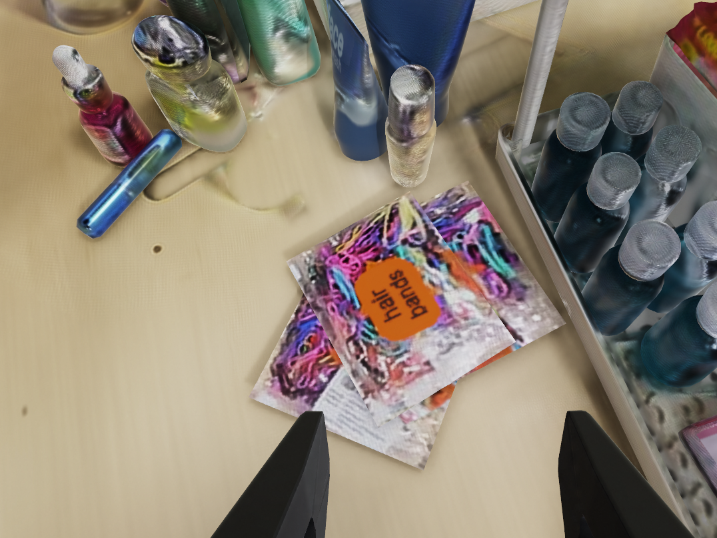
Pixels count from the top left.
How far are the pincers' tips from the clear perfume bottle at [214, 111] in inches? No need to be exact. Write numbers in words.
Answer:
thirteen inches
Suppose you drive the end effector forward by 20 inches. Would you still come up short of the small navy tube at [370, 110]?
Answer:
no
Sideways move to line up with the small pink bottle at [124, 126], please. Give it in inches. No need to be exact. Write numbers in words.
Answer:
seven inches to the left
For the small teal bottle at [689, 331], what's the left/right correction for the gripper in inches? No need to be exact. Write numbers in words.
Answer:
five inches to the right
Please report the distance between the lens and the small teal bottle at [689, 331]. Give it in inches. No need to be exact. Write numbers in words.
Answer:
twelve inches
how far left or right do the fingers have to go to be in line with the spot at [160, 67]
Give it in inches. No need to be exact. Write numbers in words.
Answer:
six inches to the left
